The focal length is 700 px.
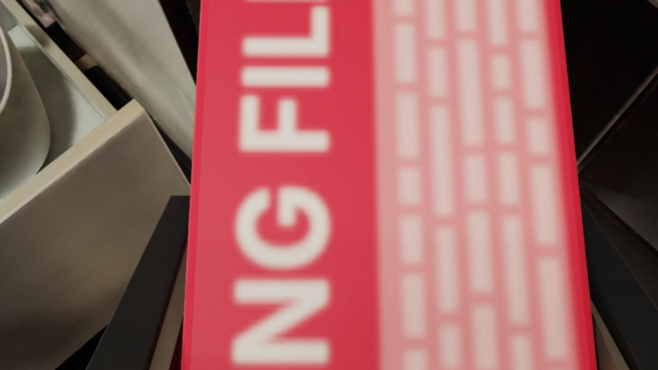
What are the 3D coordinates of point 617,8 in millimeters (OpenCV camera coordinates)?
(114, -70, 274)

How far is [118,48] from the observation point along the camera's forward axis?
798 millimetres

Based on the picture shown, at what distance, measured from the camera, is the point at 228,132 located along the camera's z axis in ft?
0.253

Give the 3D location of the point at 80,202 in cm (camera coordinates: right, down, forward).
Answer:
(-23.8, 1.7, 66.6)

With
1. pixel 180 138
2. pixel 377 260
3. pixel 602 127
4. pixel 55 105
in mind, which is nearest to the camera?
pixel 377 260

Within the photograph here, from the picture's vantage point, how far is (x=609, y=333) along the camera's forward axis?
2.97 inches

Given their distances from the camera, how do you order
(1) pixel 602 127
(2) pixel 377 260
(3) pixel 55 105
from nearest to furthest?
(2) pixel 377 260, (1) pixel 602 127, (3) pixel 55 105

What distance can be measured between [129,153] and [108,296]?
0.290 m

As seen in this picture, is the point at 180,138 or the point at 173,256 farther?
the point at 180,138

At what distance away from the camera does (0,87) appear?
1008mm

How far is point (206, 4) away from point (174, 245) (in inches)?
1.16

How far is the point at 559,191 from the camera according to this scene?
0.249ft

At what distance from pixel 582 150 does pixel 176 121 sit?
60.0cm

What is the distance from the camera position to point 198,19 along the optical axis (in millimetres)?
881

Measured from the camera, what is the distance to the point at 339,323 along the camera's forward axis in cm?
7.2

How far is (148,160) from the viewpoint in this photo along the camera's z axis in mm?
702

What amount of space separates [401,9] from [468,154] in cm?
1.9

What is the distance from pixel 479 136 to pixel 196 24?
87.4 cm

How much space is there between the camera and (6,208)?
1.965ft

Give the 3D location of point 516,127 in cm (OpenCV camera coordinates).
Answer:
(2.1, -0.6, 7.8)

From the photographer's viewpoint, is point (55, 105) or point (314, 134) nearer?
point (314, 134)

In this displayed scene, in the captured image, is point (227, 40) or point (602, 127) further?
point (602, 127)
